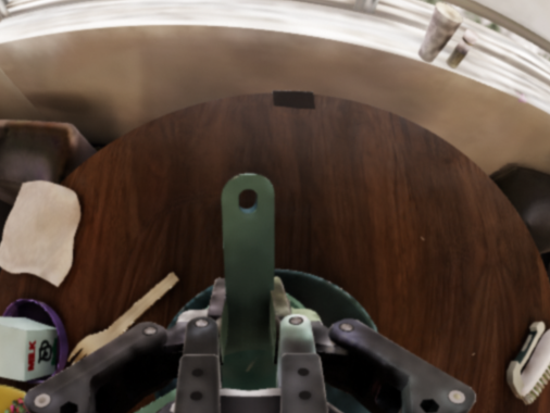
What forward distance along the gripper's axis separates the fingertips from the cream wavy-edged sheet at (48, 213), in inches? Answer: 5.8 in
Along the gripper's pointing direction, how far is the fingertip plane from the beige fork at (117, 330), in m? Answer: 0.089 m
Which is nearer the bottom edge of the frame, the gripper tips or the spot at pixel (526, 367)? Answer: The spot at pixel (526, 367)
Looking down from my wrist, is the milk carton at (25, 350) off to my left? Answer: Yes
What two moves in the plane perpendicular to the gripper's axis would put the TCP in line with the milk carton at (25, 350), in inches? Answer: 7.9 in to the left and 3.7 in down
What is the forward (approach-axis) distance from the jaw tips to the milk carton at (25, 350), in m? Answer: 0.029 m
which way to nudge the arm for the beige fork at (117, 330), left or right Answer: Left
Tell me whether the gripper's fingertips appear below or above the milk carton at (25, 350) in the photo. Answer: Above
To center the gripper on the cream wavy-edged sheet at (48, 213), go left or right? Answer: Left
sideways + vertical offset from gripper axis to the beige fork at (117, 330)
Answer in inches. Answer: 5.0 in to the left and 4.0 in down
